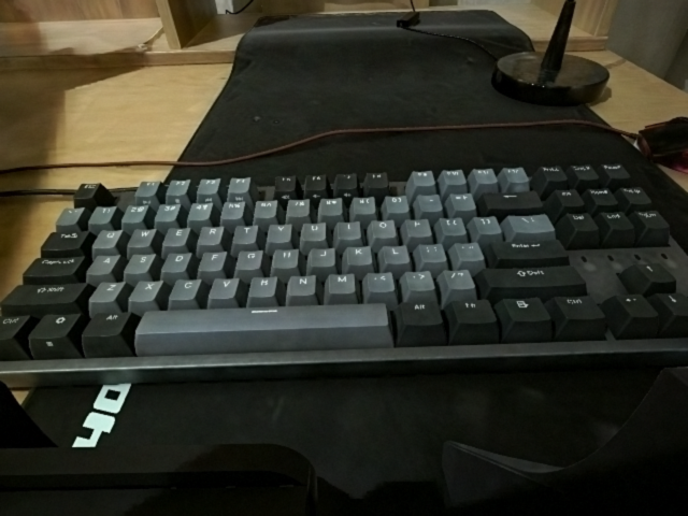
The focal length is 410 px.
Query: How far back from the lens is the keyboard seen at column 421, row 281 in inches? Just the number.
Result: 7.8
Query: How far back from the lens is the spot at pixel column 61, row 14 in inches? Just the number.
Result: 29.2
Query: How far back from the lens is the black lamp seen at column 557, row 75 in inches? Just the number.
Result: 17.0
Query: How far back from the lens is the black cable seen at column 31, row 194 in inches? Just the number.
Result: 12.4
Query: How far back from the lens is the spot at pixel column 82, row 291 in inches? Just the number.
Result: 7.8
